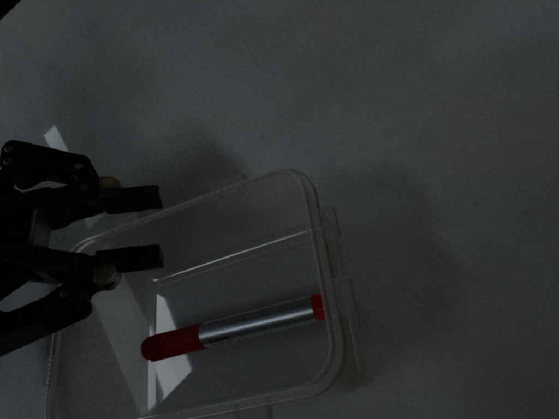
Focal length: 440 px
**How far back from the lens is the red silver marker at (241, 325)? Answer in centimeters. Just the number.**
27.9

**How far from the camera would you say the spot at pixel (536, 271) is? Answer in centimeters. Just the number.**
24.2

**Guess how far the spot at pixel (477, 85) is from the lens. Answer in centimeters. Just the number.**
30.3

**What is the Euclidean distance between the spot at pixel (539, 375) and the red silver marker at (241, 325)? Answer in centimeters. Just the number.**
16.6

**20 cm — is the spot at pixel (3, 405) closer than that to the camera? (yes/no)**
no

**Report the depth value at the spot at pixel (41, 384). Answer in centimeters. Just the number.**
35.8

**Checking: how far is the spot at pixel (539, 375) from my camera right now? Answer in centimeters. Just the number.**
22.2

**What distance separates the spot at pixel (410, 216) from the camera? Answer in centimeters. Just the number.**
28.5

